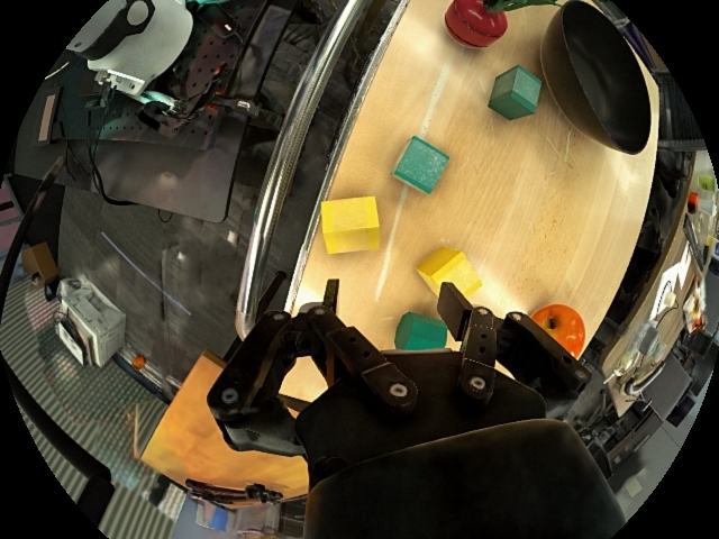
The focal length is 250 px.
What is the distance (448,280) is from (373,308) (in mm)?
78

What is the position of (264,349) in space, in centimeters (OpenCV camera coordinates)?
(-3.4, 2.9, 8.3)

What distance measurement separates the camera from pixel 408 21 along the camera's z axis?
14.7cm

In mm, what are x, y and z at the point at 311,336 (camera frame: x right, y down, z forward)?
(-21, 29, 107)

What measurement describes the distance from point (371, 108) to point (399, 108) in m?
0.023

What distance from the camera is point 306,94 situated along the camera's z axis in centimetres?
18.7

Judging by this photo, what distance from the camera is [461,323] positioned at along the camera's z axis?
127mm

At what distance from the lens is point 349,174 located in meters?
0.197

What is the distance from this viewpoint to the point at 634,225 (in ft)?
0.717

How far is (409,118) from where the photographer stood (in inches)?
7.15

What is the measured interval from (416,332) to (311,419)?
0.531ft

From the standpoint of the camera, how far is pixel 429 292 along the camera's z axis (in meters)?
0.236

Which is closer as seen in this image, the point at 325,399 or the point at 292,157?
the point at 325,399

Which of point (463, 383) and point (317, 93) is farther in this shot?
point (317, 93)

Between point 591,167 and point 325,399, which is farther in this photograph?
point 591,167

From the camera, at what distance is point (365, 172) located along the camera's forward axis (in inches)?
7.74

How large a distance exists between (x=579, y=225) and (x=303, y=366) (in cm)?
36.0
